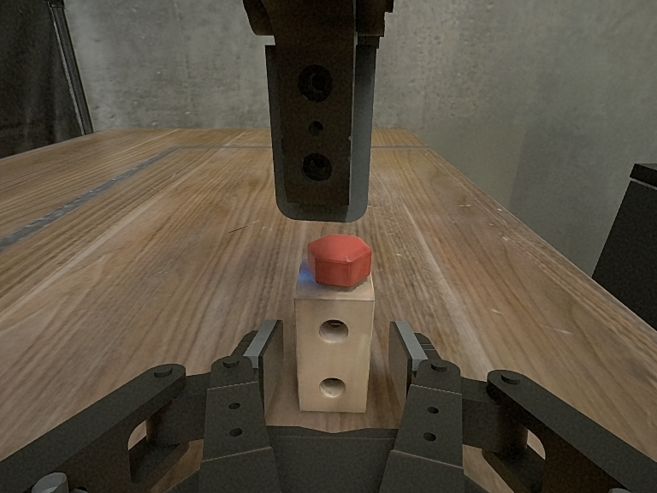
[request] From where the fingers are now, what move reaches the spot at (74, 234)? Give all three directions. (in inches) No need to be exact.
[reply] left 10 inches, then up 1 inch, then forward 7 inches
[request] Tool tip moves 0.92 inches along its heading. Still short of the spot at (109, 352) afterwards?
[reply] yes
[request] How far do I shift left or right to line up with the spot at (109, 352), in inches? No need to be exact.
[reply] left 5 inches
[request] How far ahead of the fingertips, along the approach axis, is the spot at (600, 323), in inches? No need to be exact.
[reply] 3 inches
